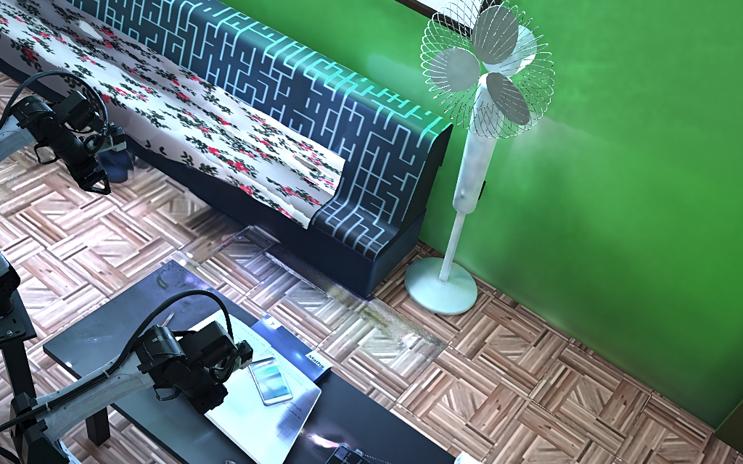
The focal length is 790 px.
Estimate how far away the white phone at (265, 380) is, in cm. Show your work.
True span ≈ 7.3 cm
Endpoints: (256, 385), (284, 373)
Apparent span = √((284 − 256)² + (385 − 373)²) = 30 px
Distance = focal length × true span / apparent span = 790 × 7.3 / 30 = 192.2 cm
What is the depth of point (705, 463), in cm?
247.4
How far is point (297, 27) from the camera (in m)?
2.803
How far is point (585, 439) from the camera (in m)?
2.463
